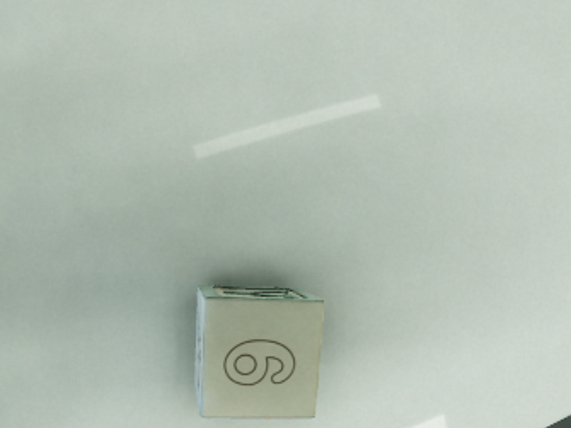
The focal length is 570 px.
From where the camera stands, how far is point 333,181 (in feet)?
0.57

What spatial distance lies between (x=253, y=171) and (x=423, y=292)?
6.5cm

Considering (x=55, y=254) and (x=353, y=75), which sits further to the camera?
(x=353, y=75)

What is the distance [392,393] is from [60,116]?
13.2 centimetres

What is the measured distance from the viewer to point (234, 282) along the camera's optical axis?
0.17m

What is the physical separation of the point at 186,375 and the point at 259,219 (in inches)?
2.01

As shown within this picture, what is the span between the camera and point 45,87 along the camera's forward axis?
155 mm

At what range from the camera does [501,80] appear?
0.612 feet

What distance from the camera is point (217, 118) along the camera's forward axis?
166 millimetres

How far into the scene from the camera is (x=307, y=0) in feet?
0.57

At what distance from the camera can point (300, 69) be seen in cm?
17.1

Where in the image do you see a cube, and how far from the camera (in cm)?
[266,347], 13.6 cm

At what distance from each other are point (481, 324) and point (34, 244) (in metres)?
0.14

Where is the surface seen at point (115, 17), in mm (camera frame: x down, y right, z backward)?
(-60, -48, -160)

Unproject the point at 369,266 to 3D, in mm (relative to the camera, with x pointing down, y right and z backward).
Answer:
(16, 26, -174)

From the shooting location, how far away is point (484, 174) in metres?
0.18

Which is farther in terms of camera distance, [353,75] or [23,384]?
[353,75]
